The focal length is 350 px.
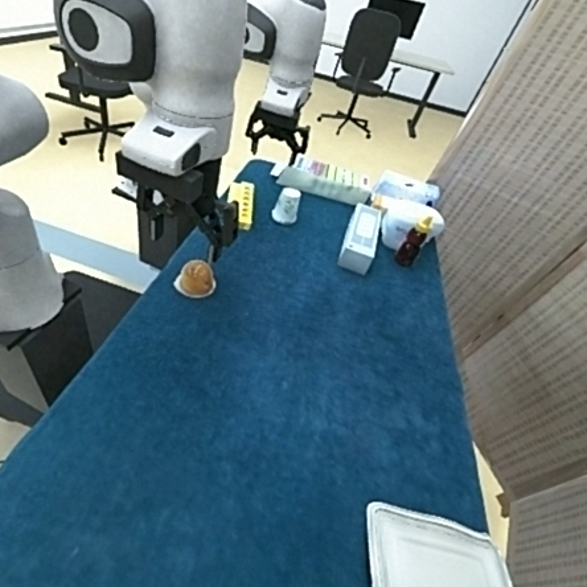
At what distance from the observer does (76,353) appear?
0.73 metres

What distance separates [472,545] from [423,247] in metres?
0.79

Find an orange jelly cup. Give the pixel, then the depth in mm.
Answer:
[188, 283], 728 mm

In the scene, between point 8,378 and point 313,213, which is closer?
point 8,378

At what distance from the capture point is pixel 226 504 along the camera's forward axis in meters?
0.51

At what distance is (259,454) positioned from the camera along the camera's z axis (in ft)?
1.86

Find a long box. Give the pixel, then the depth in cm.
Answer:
(354, 243), 93.2 cm

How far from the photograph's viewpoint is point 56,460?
476mm

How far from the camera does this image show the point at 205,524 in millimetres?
486

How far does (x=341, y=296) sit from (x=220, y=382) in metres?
0.38

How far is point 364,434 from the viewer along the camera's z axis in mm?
643

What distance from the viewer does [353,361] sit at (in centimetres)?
74.5

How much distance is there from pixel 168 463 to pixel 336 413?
0.30 meters

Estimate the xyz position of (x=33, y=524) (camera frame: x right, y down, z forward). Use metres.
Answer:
(-0.332, 0.291, 0.427)

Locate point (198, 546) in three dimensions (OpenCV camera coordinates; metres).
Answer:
(-0.128, 0.326, 0.468)

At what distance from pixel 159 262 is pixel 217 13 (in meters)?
0.90

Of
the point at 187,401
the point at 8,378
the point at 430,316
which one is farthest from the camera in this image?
the point at 430,316

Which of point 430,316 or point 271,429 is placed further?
point 430,316

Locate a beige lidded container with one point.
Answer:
[459, 569]

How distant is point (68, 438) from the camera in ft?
1.64
